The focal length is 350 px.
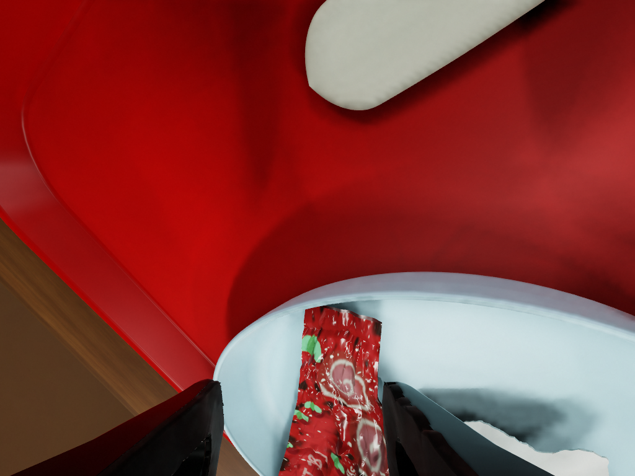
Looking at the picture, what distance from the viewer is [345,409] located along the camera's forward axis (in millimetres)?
128

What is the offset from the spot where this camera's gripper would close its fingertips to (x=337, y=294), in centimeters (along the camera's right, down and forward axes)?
(0.8, -2.7, 0.1)

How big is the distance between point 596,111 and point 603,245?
0.032 m

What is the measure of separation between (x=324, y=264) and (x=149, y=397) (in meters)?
0.200

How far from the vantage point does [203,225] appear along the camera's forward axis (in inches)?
4.84

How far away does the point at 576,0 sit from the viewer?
61 millimetres

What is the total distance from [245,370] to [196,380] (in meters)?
0.039

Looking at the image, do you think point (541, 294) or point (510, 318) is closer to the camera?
point (541, 294)

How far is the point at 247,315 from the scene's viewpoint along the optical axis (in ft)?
0.471

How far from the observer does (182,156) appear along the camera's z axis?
10.9 cm

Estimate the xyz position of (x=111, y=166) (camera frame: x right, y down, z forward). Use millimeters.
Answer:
(-71, -25, 122)

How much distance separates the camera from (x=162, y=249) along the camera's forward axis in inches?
5.43

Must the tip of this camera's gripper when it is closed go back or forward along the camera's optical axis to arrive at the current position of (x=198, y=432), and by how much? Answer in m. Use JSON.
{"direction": "back", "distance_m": 0.018}

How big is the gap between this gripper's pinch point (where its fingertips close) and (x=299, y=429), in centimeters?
7.3

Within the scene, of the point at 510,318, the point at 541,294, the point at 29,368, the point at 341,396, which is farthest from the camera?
the point at 29,368

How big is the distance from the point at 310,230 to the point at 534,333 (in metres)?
0.069

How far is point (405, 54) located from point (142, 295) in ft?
0.475

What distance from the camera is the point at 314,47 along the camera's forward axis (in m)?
0.073

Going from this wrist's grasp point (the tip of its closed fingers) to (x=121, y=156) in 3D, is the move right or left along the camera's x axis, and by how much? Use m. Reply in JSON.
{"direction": "left", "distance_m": 0.062}

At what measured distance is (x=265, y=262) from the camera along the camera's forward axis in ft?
0.403

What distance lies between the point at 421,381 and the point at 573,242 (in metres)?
0.069

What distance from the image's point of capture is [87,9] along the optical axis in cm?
9.2

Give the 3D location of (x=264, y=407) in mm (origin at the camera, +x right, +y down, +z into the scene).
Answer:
(-25, 81, 170)

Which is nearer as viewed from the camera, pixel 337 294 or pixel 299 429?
pixel 337 294

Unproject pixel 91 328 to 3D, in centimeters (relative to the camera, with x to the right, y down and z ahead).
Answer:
(-13.5, 5.4, 21.0)

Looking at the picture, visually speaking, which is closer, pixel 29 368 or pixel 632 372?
pixel 632 372

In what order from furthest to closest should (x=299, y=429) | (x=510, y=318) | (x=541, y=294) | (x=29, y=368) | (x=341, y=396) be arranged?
(x=29, y=368)
(x=299, y=429)
(x=341, y=396)
(x=510, y=318)
(x=541, y=294)
